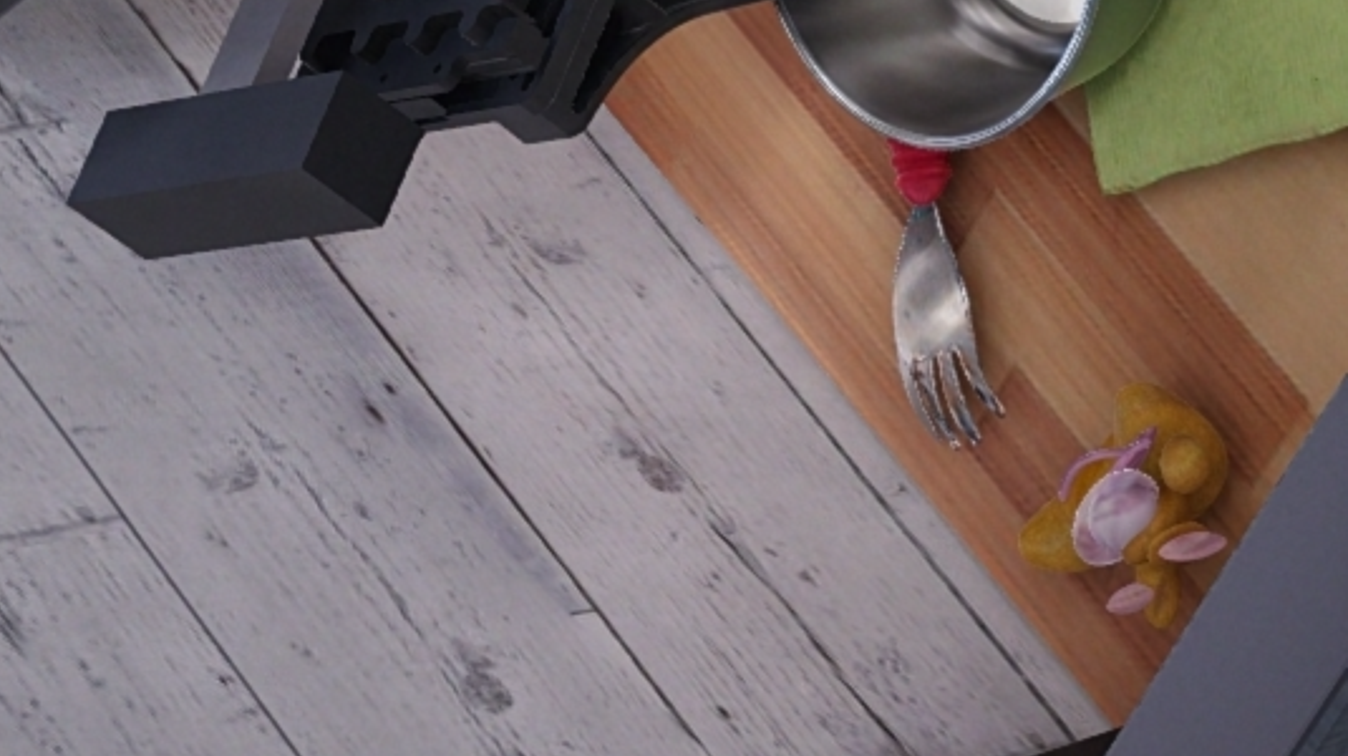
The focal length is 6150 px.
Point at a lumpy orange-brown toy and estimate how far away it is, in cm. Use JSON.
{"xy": [1152, 432], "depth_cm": 141.8}
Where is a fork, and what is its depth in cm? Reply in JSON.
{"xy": [923, 250], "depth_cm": 149.7}
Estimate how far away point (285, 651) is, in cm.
138.4
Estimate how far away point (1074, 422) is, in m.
1.484
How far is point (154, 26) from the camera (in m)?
1.542
